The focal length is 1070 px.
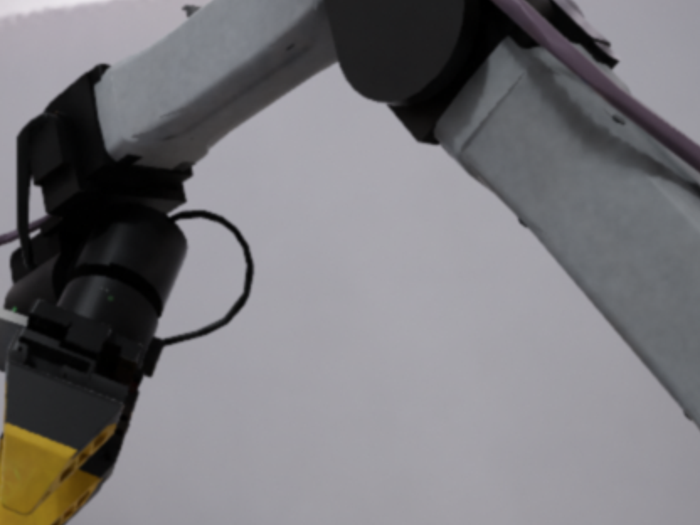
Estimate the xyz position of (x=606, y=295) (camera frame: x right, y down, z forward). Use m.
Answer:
(0.088, 0.012, 0.400)

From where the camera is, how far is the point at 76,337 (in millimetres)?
516

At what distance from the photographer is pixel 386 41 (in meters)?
0.441

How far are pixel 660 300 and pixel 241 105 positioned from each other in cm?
25.3

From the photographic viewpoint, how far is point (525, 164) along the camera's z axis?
1.378 feet

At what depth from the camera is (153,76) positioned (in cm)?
56.9

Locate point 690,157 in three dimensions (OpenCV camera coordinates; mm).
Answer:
(111, -34, 385)

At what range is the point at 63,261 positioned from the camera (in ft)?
2.069

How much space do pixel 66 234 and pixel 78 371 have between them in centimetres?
15.3

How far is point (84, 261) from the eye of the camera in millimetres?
585

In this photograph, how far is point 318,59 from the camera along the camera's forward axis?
53.1 centimetres

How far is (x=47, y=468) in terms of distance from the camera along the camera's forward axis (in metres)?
0.478

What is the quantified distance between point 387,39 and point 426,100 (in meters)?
0.029

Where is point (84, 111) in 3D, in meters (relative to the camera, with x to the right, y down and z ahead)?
(-0.149, -0.085, 0.595)

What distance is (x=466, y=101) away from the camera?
431 millimetres

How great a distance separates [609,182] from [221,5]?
9.07 inches
